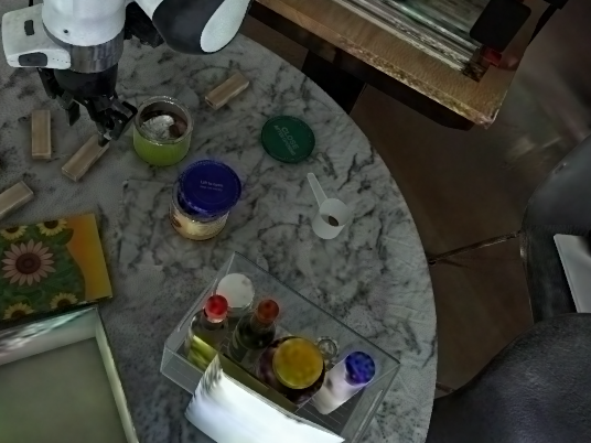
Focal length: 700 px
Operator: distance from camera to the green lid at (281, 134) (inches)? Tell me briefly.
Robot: Somewhere near 43.4 in.
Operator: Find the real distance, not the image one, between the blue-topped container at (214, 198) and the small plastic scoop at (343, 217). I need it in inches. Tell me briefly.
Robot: Around 8.0 in.
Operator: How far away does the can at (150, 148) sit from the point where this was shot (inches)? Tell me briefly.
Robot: It's 39.1 in away.
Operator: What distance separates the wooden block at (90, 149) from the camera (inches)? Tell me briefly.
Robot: 39.5 in or so.
